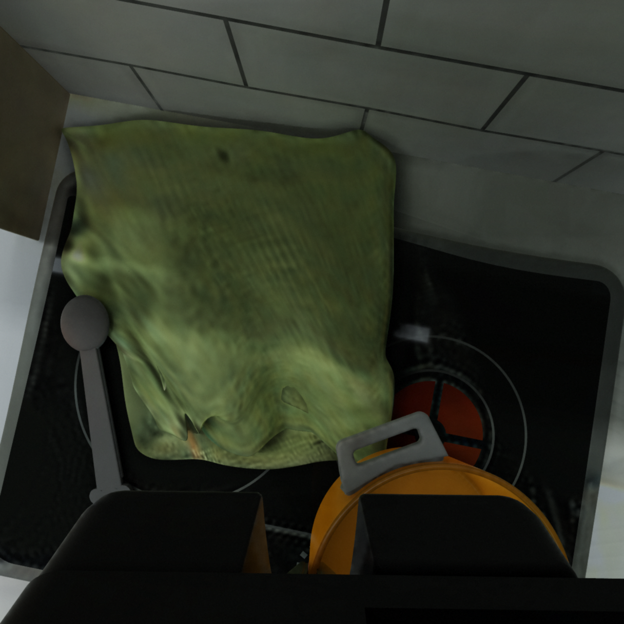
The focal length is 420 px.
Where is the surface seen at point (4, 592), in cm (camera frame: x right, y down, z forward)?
(-14.5, 13.2, 19.7)

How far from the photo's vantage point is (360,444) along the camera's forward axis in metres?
0.134

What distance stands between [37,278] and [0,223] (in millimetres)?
30

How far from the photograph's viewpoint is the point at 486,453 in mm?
193

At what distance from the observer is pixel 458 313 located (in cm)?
19.6

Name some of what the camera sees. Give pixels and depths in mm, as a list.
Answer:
- green cloth (300, 230): 188 mm
- grey utensil (89, 326): 189 mm

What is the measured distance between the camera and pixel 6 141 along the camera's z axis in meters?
0.175

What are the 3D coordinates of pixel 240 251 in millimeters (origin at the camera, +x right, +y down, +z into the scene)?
(-33, -28, 191)

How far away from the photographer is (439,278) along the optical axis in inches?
7.77

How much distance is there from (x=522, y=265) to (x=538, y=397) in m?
0.062

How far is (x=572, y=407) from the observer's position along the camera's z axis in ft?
0.635

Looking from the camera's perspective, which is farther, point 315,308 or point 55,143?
point 55,143

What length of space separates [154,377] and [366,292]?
0.103 m

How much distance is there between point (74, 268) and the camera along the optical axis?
0.196m

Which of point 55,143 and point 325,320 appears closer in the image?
point 325,320

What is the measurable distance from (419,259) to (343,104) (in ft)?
0.249

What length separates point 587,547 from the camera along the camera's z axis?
0.190 meters
